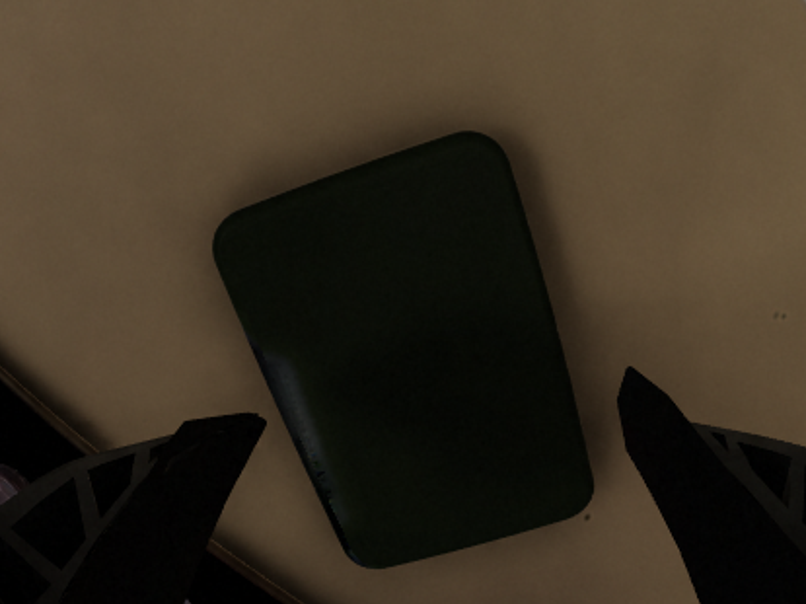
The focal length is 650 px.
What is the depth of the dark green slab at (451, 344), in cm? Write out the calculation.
Real size ≈ 6.4 cm
Edge pixels: (276, 403), (552, 311)
Size in pixels = sqrt((552 - 276)^2 + (403 - 311)^2) = 291 px
Distance from the camera = focal length * real size / size in pixels = 650 * 6.4 / 291 = 14.3 cm
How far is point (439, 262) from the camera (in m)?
0.13
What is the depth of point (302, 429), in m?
0.15
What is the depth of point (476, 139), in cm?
12.3
